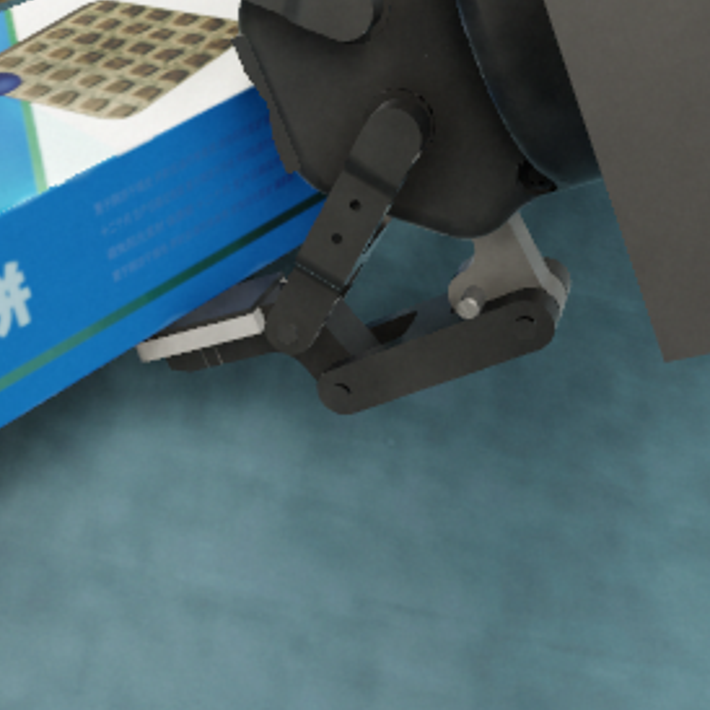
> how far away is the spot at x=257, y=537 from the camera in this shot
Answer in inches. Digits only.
11.3
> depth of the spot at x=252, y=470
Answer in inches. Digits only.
11.7
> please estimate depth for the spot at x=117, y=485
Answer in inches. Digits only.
11.3
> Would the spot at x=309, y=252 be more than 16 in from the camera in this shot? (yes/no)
no
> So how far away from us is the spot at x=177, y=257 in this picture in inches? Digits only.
10.4
